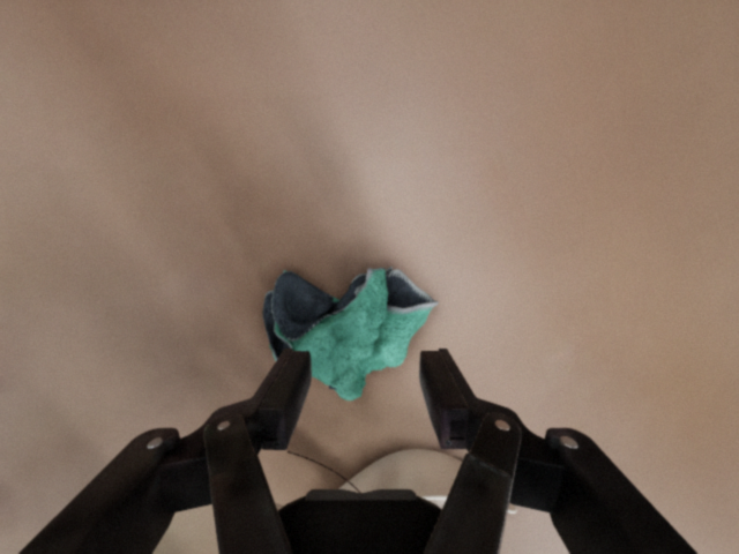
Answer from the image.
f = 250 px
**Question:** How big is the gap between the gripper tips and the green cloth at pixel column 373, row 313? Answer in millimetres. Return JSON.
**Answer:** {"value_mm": 62}

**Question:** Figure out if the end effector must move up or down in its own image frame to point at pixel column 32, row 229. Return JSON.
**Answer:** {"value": "up"}

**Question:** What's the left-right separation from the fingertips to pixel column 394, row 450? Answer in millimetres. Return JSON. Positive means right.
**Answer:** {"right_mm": 30}

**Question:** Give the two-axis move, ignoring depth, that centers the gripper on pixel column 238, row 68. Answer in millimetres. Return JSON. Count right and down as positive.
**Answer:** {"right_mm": -101, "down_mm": -197}

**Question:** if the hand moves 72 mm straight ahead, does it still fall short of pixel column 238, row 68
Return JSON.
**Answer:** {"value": true}

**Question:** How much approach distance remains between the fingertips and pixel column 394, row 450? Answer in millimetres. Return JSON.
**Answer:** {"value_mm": 88}

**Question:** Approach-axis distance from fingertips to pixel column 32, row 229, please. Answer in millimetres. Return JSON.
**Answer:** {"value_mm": 90}

